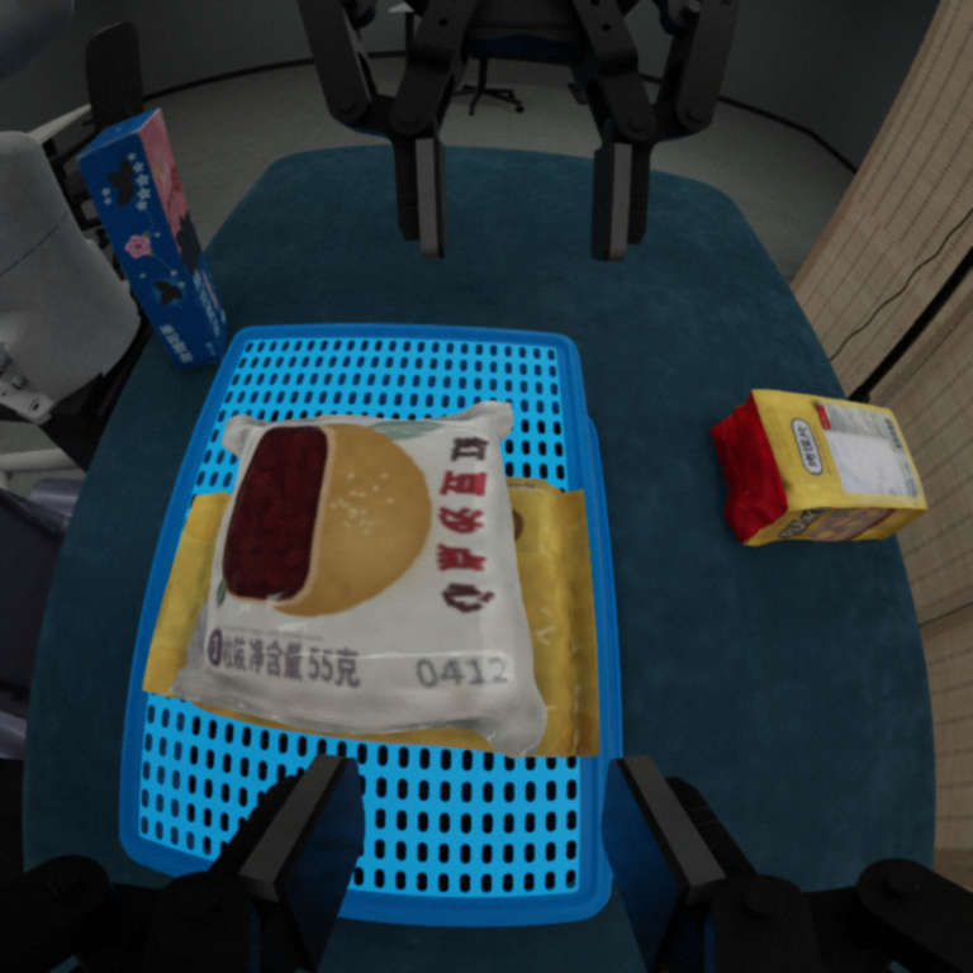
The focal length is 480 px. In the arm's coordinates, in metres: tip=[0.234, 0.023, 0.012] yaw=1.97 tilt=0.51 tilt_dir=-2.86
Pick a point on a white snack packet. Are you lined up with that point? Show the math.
White snack packet: at (428, 612)
Going straight down, the gripper lands at: (468, 772)
Gap right in the image ≈ -0.011 m
Gap up in the image ≈ 0.043 m
Image right, in the arm's axes = (cos(yaw), sin(yaw)) = (cos(1.97), sin(1.97)) = (-0.389, 0.921)
Image up, in the arm's axes = (-sin(yaw), cos(yaw)) = (-0.921, -0.389)
Move = gap right × image right + gap up × image up = -0.011 × (-0.389, 0.921) + 0.043 × (-0.921, -0.389) = (-0.035, -0.027) m
Goal = tip + move = (0.234, 0.023) + (-0.035, -0.027) = (0.199, -0.004) m
Distance to move = √((-0.035)² + (-0.027)²) = 0.044 m
Lined up (within 0.02 m)? 0.044 ≥ 0.02, so no
